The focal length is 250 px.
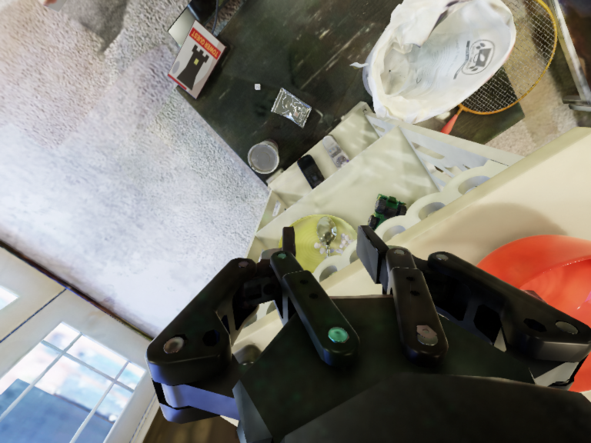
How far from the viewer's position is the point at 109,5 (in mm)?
1037

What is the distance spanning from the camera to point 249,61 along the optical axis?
770 mm

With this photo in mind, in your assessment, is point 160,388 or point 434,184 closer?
point 160,388

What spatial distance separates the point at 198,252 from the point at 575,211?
5.298 feet

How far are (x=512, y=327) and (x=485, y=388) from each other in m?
0.060

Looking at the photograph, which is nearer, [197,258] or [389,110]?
[389,110]

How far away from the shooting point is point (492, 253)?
179 millimetres

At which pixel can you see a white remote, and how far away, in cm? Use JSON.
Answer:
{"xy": [341, 155], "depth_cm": 77.6}

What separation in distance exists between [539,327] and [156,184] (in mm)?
1549

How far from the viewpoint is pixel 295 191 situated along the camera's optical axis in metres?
0.862

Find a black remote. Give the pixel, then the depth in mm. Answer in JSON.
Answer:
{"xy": [308, 170], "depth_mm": 806}

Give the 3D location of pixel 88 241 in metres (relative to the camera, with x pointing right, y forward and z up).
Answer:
(-1.277, 1.562, -0.121)

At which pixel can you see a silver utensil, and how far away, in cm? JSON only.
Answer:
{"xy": [328, 228], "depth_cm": 55.8}

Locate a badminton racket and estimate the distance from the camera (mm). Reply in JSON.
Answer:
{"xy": [449, 126], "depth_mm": 805}

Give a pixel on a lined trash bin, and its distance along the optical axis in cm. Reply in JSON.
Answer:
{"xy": [453, 60], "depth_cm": 55.8}

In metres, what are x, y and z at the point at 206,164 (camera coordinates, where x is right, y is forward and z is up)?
(-0.459, 1.308, 0.292)

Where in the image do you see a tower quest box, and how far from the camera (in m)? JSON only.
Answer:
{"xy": [191, 53], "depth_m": 0.755}

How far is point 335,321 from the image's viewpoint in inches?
3.01

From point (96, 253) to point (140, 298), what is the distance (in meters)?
0.408

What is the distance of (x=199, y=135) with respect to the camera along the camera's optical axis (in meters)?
1.244

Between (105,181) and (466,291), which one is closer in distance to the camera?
(466,291)

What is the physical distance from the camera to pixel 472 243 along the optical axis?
18.5 cm

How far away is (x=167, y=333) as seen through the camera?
3.10 inches
